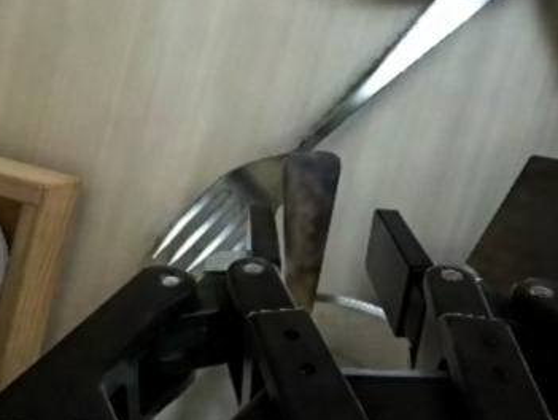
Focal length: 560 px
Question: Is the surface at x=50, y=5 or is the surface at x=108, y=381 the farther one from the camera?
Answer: It's the surface at x=50, y=5.

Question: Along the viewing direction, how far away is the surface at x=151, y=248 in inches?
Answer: 9.2 inches.

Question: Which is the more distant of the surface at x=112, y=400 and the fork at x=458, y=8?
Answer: That would be the fork at x=458, y=8.

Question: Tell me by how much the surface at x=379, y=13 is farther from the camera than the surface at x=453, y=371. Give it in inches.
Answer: Around 5.5 inches, I think.

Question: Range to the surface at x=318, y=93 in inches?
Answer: Approximately 9.3 inches.

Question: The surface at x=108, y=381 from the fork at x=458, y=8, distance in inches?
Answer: About 8.1 inches.

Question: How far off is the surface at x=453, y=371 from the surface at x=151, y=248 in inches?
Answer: I get 6.3 inches.

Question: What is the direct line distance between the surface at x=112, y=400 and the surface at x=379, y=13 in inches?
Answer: My estimate is 7.5 inches.

